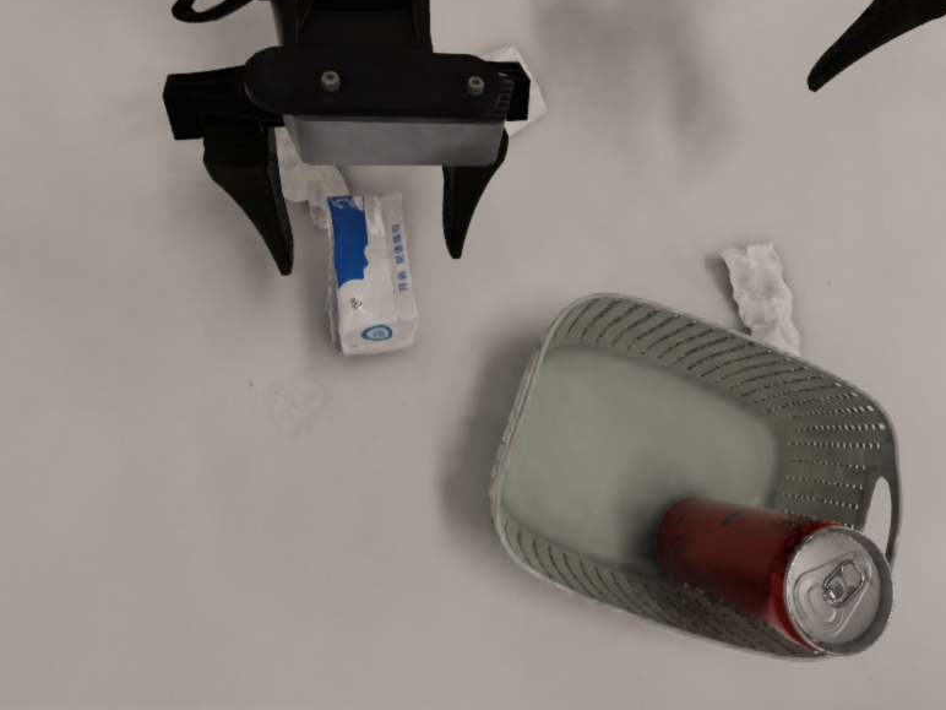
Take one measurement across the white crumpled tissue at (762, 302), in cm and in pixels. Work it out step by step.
Actual size: about 3.8 cm
Opposite edges: (738, 309), (791, 294)
Apparent size = sqrt((791 - 738)^2 + (309 - 294)^2) = 55 px
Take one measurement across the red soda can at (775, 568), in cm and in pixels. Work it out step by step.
Actual size: about 5.8 cm
Opposite edges: (751, 621), (801, 515)
Apparent size = sqrt((801 - 751)^2 + (621 - 515)^2) = 117 px
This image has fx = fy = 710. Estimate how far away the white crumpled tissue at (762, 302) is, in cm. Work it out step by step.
Distance = focal length * actual size / apparent size = 710 * 3.8 / 55 = 49.1 cm
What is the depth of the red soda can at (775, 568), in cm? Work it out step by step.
Distance = focal length * actual size / apparent size = 710 * 5.8 / 117 = 35.2 cm
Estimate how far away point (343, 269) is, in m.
0.326
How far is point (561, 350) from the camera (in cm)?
45.1
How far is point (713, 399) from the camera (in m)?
0.471
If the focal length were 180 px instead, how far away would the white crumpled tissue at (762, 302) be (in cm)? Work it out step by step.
Distance = focal length * actual size / apparent size = 180 * 3.8 / 55 = 12.4 cm
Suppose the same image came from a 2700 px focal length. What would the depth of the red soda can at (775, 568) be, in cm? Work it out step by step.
Distance = focal length * actual size / apparent size = 2700 * 5.8 / 117 = 133.8 cm
